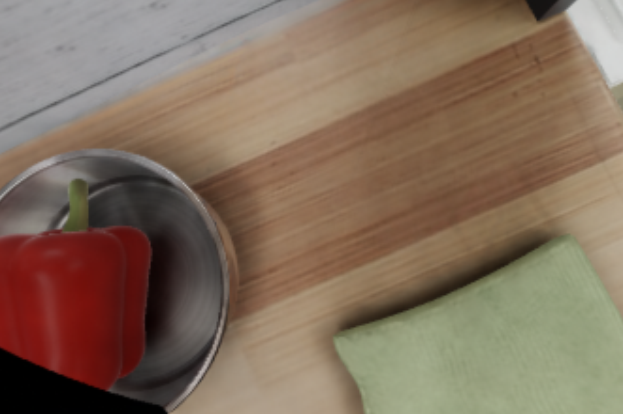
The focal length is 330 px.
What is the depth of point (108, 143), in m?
0.147
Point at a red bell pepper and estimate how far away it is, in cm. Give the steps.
Location: (91, 317)
Opposite edges: (29, 233), (129, 373)
Size in pixels = √((129 - 29)² + (373 - 233)²) = 172 px
Actual size ≈ 5.8 cm
Distance = focal length · actual size / size in pixels = 330 · 5.8 / 172 = 11.1 cm
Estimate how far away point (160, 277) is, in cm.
13.9
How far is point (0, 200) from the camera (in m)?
0.117
